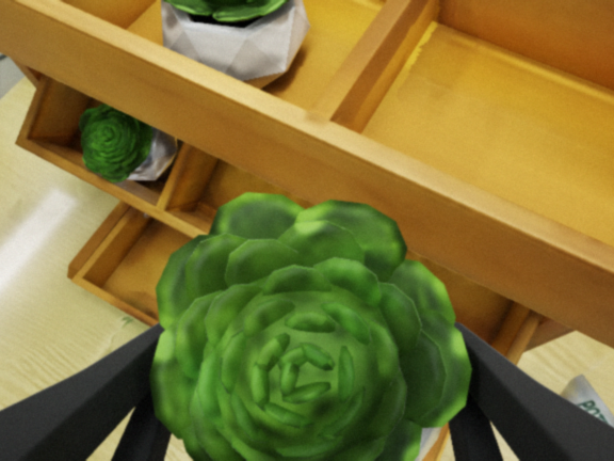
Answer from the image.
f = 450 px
What's the distance to the green succulent at pixel (337,372) from the camera position? [centimetres] Roughly is fine. Just the number. 8
Check: the spot at (403,79) nearer than 9.1 centimeters to camera? no
Please report the distance between the lens and the spot at (463,263). [centimetres] Roughly is fine. Just the number. 17
What is the depth value of the spot at (305,248)? [centimetres] Roughly is fine. Just the number. 9
Depth to the spot at (142,219), please. [centimetres] Roughly is fine. Just the number. 56
Is the spot at (220,132) out past 10 centimeters from the camera? yes
